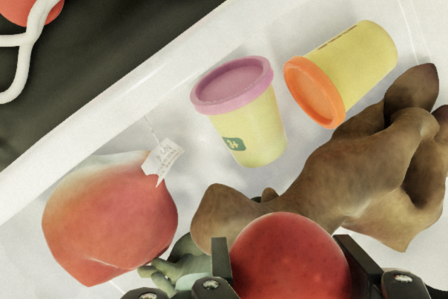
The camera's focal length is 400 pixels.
<question>closest to fingertips? the plush toy at pixel 96,231 / the yellow tub at pixel 366,55
Tell me briefly.</question>
<answer>The plush toy is the nearer one.</answer>
